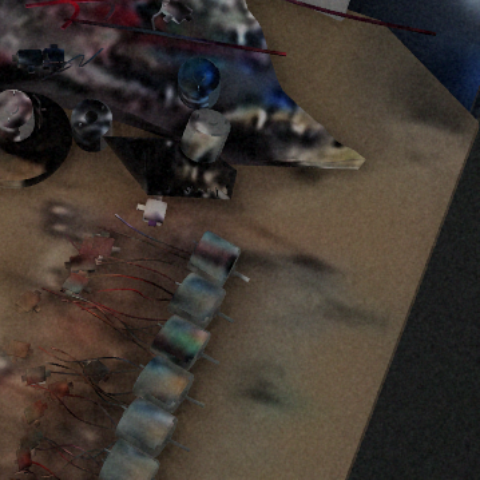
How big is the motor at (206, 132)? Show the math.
Physical size ≈ 3.2 cm
Edges: (195, 160), (215, 111)
Size in pixels = sqrt((215 - 195)^2 + (160 - 111)^2) = 53 px
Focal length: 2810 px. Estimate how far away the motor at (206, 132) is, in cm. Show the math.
Depth = focal length * physical size / size in pixels = 2810 * 3.2 / 53 = 169.7 cm
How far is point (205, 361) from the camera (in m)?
1.594
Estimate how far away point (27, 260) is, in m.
1.624
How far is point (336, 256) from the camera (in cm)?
161.7
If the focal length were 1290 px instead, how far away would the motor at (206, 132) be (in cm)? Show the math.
Depth = focal length * physical size / size in pixels = 1290 * 3.2 / 53 = 77.9 cm
